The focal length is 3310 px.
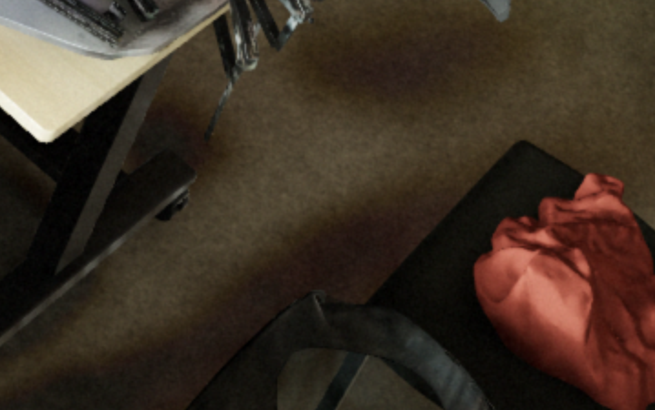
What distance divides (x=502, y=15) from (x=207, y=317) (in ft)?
3.16

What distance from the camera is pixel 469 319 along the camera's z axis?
4272 millimetres

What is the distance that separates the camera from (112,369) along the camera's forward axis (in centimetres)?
464.7

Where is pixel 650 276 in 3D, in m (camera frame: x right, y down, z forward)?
(0.422, 0.093, 4.346)

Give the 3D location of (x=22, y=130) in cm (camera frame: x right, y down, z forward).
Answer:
(-43.5, -10.7, 471.6)

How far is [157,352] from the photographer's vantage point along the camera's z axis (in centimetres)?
469.0

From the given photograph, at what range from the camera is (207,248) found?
483.5cm

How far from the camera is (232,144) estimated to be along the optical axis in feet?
16.32

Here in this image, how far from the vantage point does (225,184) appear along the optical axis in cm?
492.0

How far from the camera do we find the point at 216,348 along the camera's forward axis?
472.8 centimetres

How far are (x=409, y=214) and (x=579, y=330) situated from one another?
2.778 ft

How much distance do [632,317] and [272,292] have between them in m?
0.72

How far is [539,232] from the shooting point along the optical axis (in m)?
4.27

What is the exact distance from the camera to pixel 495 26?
208.84 inches

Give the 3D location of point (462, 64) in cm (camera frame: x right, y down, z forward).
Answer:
(21.3, -22.2, 522.9)
